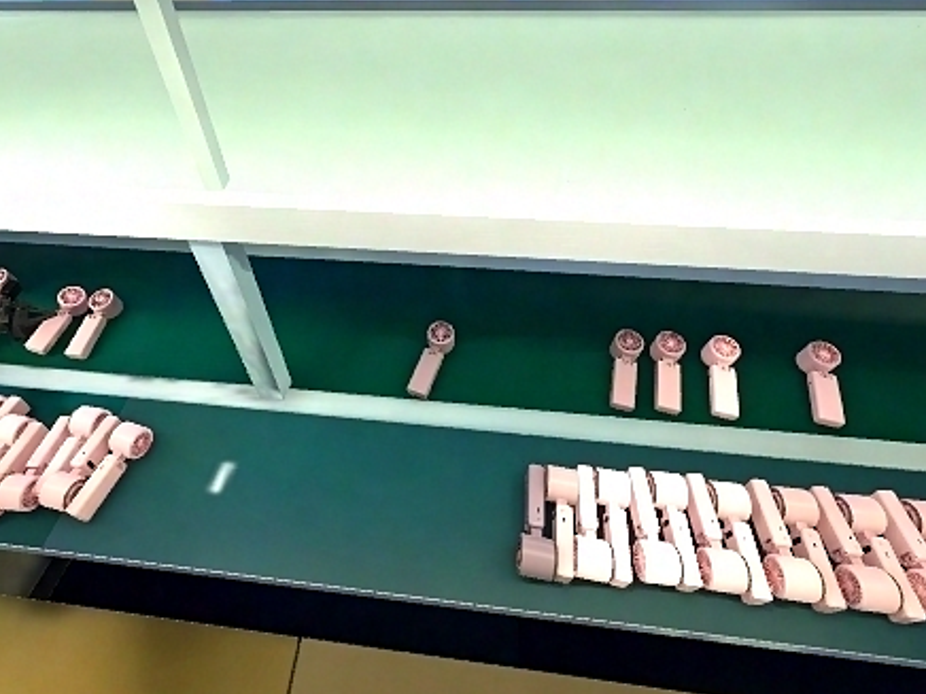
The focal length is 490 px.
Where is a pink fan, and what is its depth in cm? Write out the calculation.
Position in the image: (71, 304)
Edges: (38, 354), (81, 289)
Size in the image = sqrt((81 - 38)^2 + (354 - 289)^2) = 78 px
True size: about 18.3 cm
Distance from the camera = focal length * true size / size in the image = 490 * 18.3 / 78 = 115.0 cm
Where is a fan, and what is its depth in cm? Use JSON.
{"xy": [801, 516], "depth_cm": 80.9}
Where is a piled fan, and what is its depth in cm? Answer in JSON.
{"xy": [126, 438], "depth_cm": 94.0}
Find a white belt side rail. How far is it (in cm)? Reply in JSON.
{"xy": [449, 417], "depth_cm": 101.4}
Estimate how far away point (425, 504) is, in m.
0.893
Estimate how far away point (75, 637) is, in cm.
89.0
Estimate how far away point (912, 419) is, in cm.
98.5
